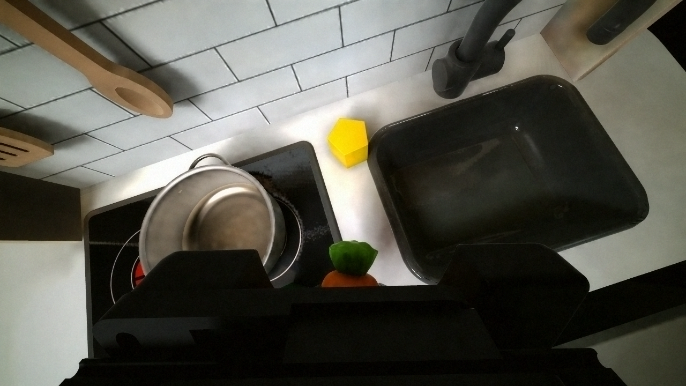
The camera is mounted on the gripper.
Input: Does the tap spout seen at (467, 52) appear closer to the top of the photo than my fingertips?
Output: yes
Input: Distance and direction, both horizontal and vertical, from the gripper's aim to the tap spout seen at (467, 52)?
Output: right 4.4 inches and up 5.6 inches
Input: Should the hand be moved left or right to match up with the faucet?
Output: right
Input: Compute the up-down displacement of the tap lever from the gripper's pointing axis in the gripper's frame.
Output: up 5.7 inches
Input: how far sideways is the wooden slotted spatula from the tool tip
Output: left 10.3 inches
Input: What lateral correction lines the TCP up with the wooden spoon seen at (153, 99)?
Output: left 5.6 inches
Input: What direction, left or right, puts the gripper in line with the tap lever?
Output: right
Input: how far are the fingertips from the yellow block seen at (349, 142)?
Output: approx. 5.2 inches
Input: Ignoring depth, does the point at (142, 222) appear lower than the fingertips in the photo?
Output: no
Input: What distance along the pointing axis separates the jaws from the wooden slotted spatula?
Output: approx. 2.8 inches
